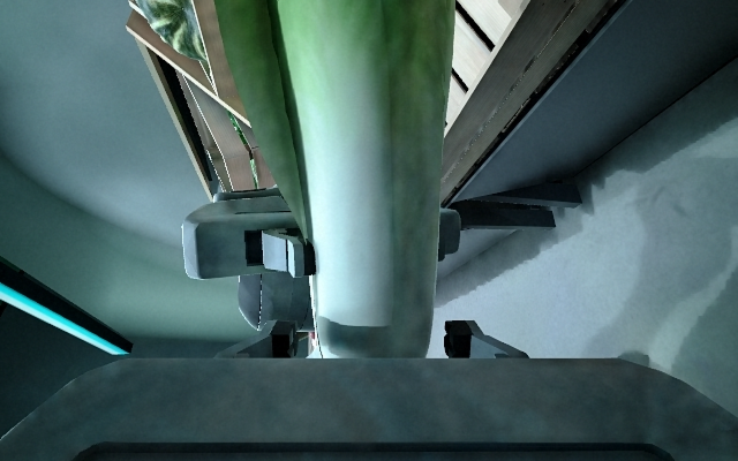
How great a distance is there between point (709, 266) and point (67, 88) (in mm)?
1719

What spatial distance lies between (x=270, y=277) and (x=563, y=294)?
2.563ft

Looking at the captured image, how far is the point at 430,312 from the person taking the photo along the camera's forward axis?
168mm

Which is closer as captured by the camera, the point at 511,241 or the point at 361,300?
the point at 361,300

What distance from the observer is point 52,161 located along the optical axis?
1.31 m

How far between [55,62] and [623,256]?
162.5cm

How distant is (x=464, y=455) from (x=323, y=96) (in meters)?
0.14

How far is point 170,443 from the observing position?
0.268ft

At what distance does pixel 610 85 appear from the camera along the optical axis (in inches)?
18.18

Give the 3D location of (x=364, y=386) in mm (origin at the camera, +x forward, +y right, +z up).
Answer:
(101, -1, -49)

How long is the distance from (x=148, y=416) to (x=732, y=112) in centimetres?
80.1

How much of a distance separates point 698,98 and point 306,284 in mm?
727

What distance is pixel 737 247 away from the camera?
500 millimetres

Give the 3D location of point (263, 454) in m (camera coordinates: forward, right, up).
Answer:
(0.081, -0.026, -0.056)

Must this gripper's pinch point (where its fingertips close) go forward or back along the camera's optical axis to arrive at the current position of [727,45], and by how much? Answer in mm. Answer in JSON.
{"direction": "forward", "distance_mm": 292}

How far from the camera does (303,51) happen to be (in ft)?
0.47

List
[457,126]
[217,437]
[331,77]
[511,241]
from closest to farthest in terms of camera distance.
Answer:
[217,437] < [331,77] < [457,126] < [511,241]

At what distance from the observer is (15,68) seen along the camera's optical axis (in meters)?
0.99

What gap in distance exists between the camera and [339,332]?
160 millimetres

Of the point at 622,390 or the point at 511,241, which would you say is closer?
the point at 622,390

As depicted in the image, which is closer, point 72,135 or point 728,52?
point 728,52

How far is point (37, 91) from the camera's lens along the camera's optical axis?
106.1 cm

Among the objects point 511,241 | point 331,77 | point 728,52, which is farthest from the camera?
point 511,241

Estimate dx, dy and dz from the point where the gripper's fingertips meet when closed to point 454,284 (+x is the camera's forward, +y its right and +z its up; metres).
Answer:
(1.228, 0.371, -0.179)

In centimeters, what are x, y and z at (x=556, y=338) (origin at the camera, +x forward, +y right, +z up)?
(84.1, 48.7, -28.0)

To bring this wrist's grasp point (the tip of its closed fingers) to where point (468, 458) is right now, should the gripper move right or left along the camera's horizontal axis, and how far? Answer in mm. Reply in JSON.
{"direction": "right", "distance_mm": 24}

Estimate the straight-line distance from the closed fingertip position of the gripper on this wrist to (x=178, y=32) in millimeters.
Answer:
668
